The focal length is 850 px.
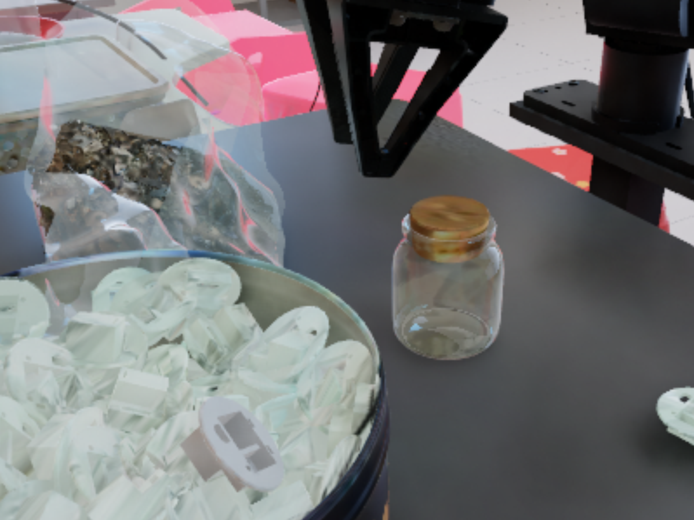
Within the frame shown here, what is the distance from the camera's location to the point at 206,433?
24.0 cm

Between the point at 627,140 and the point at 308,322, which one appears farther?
the point at 627,140

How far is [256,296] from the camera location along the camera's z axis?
35.5cm

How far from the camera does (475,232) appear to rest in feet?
1.248

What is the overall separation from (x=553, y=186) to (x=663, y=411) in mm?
257

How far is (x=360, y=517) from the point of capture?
24.8 centimetres

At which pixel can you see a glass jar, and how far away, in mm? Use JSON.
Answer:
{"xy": [465, 280], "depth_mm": 381}

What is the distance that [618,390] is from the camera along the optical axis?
379mm

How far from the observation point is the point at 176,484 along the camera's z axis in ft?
0.797

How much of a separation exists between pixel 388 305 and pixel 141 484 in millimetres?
216

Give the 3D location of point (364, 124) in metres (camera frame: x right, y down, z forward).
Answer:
(0.007, -0.055, 0.346)

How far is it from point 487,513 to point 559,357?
0.360 ft

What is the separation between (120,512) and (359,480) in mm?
66

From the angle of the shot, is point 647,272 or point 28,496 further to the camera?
point 647,272

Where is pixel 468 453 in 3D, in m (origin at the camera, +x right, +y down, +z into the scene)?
(0.051, 0.080, 0.348)

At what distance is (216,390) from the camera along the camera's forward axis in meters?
0.314

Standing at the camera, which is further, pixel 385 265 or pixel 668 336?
pixel 385 265

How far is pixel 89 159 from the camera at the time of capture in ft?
1.554
